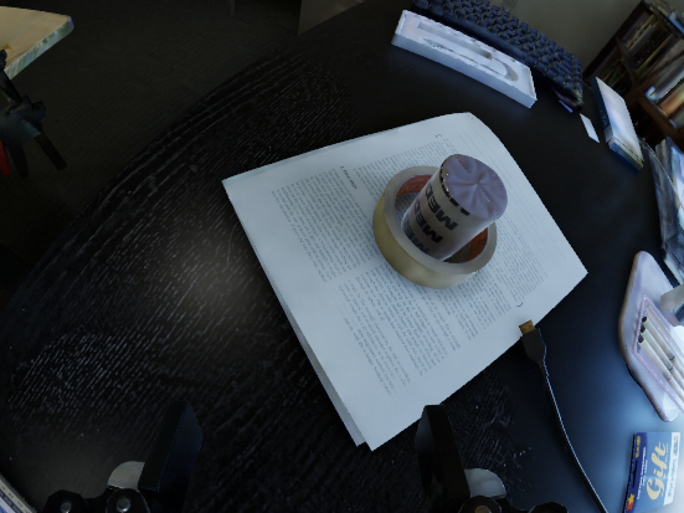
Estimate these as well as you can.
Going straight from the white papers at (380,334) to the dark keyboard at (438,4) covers fifty centimetres.
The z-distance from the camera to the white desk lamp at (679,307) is twenty-nine centimetres.
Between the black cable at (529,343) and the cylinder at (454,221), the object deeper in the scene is the black cable.
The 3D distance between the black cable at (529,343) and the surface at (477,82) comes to thirty-four centimetres.
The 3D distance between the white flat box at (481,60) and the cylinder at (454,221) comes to thirty-four centimetres.
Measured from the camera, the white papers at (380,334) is twenty-three centimetres away.
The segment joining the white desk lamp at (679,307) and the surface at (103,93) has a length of one hundred eighty-five centimetres.
